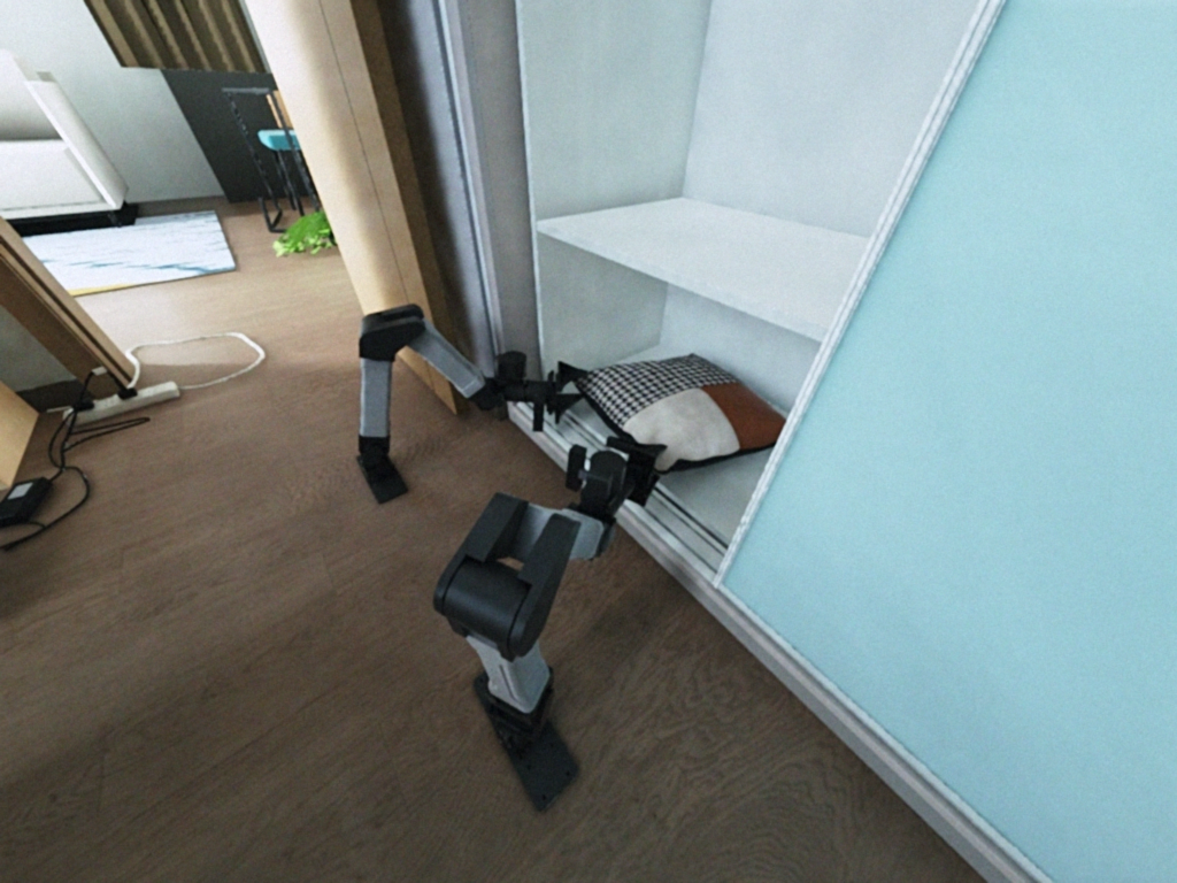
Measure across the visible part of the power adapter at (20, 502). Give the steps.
True size: about 12.3 cm
Edge pixels: (5, 525), (38, 477)
Apparent size = sqrt((38 - 5)^2 + (525 - 477)^2) = 58 px
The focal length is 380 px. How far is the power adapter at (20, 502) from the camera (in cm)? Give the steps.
Depth = focal length * true size / apparent size = 380 * 12.3 / 58 = 80.6 cm
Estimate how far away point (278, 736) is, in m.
0.57
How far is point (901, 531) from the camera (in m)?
0.39
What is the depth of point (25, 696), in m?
0.60
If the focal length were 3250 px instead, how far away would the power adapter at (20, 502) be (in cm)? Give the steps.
Depth = focal length * true size / apparent size = 3250 * 12.3 / 58 = 689.2 cm
